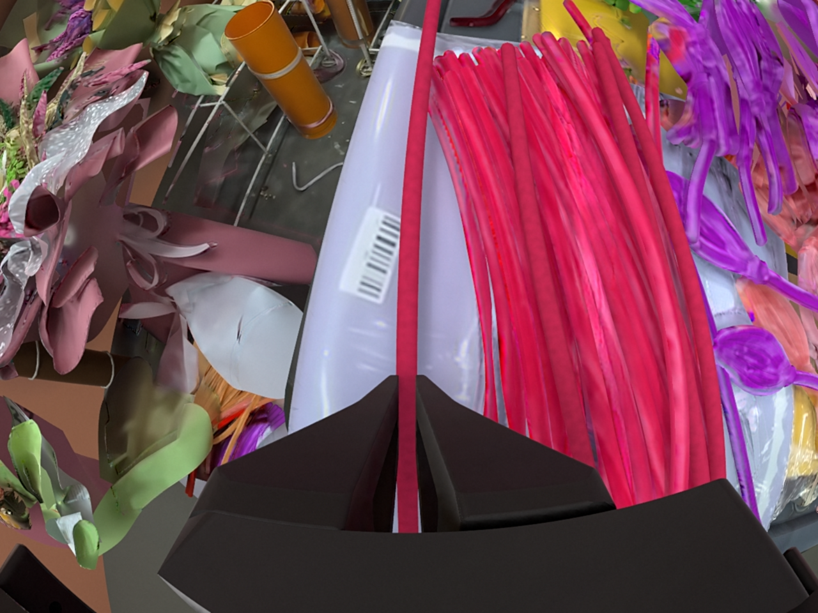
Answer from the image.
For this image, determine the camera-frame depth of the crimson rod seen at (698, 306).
10.9 cm
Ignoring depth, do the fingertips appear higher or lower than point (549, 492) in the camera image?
higher
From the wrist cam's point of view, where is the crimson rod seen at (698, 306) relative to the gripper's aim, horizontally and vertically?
11.3 cm to the right, 2.7 cm up
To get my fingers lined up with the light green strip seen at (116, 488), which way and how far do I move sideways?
34.6 cm to the left
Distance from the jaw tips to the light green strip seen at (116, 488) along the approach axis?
9.9 cm
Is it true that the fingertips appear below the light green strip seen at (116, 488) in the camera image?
no
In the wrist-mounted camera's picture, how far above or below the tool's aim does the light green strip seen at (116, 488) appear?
24.0 cm down
